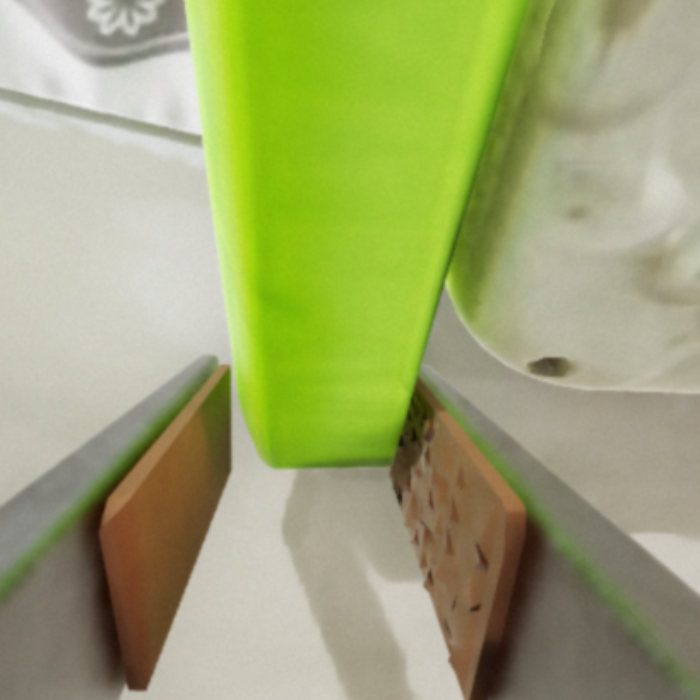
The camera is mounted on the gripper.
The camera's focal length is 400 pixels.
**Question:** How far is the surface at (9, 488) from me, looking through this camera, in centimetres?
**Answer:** 10.5

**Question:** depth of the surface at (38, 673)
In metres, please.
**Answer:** 0.027

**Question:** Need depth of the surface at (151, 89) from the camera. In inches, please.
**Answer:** 4.5

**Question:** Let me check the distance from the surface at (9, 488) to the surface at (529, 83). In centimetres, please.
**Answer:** 14.9

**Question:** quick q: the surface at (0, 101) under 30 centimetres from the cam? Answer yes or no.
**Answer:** yes

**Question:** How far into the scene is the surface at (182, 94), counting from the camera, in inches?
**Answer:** 4.5

